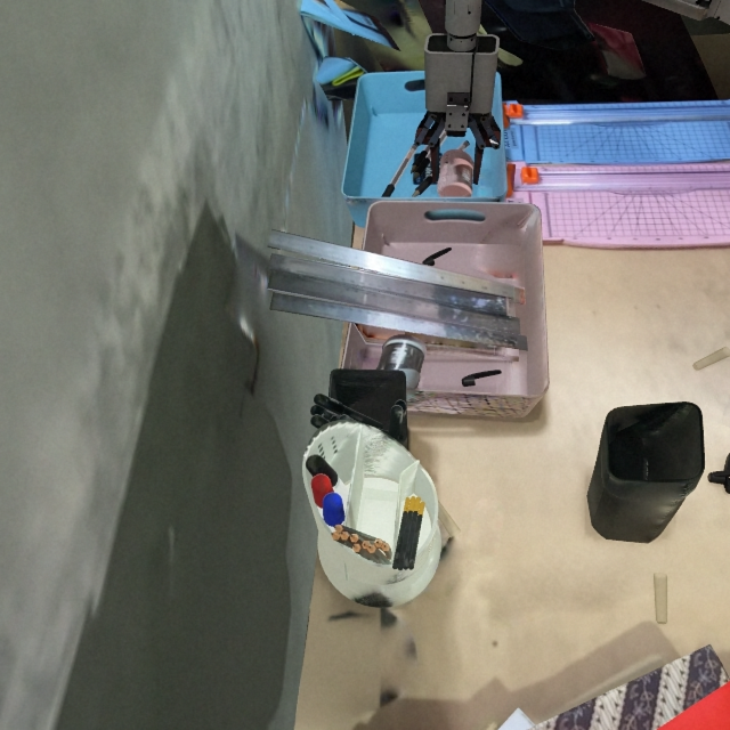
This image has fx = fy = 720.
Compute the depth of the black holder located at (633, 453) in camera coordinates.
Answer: 676 millimeters
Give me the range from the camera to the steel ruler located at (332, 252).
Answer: 884 millimeters
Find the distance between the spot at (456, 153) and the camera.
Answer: 1014 millimeters
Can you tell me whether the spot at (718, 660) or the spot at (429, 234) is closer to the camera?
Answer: the spot at (718, 660)
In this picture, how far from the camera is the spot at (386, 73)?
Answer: 1127 millimeters
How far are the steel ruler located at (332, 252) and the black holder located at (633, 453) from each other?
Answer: 421 millimeters
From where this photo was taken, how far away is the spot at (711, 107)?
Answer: 1099 millimeters
